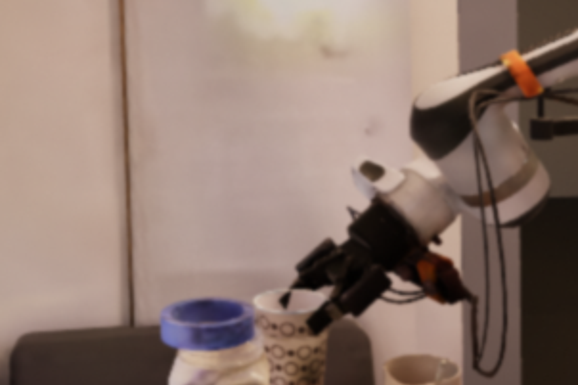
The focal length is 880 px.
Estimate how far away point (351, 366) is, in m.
2.32
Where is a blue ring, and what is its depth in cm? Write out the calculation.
Pixel: (228, 328)
Edge pixels: (161, 323), (254, 323)
Span in the image = 254 − 161 = 93 px
True span ≈ 9.4 cm
Distance from the camera = focal length × true span / span in the image = 880 × 9.4 / 93 = 88.9 cm
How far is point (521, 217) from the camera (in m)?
0.96
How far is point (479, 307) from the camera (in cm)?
250.8
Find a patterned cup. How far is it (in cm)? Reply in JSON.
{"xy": [280, 320], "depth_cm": 100.2}
